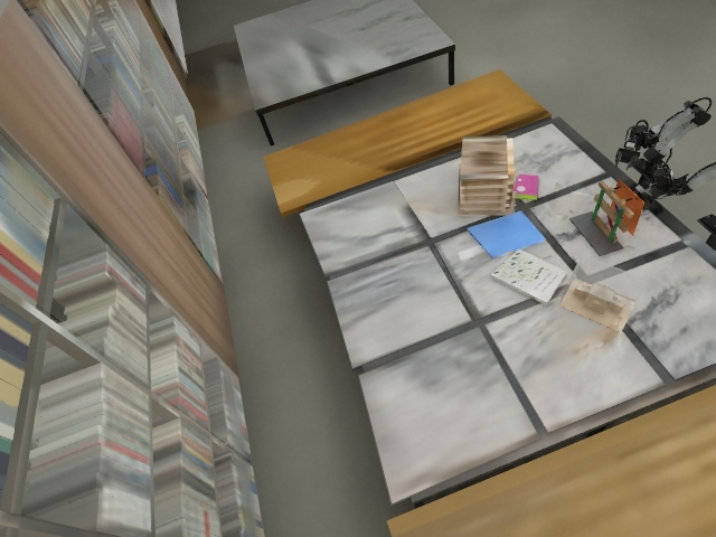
[request] What's the extra depth of the pink booklet located at 524,185 beyond the transparent panels located at 603,294?
[reply] 0.70 m
[request] What's the extra depth of the point at 312,201 beyond the point at 637,144?
[reply] 0.64 m
[request] distance from camera to the blue folder located at 503,238?
[reply] 2.41 m
[request] Order the white printed box located at 542,284 and the point at 349,129 by distance to the camera: which is closest?
[reply] the white printed box located at 542,284
[request] Can you tell if the wooden lattice model located at 481,170 is more than 1 m away from the camera? (Y/N)
[reply] Y
[request] Which one's nearer, the point at 451,458 or the point at 392,338?
[reply] the point at 451,458
[request] what depth is the point at 674,184 at
[reply] 2.15 m
[request] Checking: how far is the pink booklet located at 524,185 from the white printed box located at 542,284?
[reply] 0.72 m
